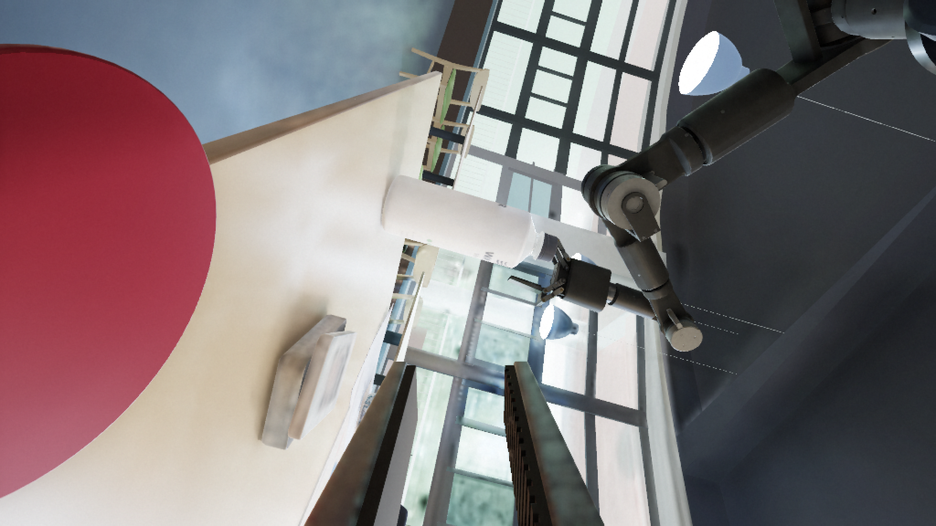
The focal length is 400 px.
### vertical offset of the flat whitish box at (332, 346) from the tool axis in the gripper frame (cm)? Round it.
It's 4 cm down.

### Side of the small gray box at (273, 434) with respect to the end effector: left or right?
Looks like left.

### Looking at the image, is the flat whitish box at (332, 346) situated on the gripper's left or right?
Left, as far as I can tell.

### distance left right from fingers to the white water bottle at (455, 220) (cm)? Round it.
Approximately 1 cm to the left.

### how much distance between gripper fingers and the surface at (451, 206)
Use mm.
Something like 310 mm.

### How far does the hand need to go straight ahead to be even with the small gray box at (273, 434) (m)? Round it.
0.09 m ahead.

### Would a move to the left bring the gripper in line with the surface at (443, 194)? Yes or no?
yes

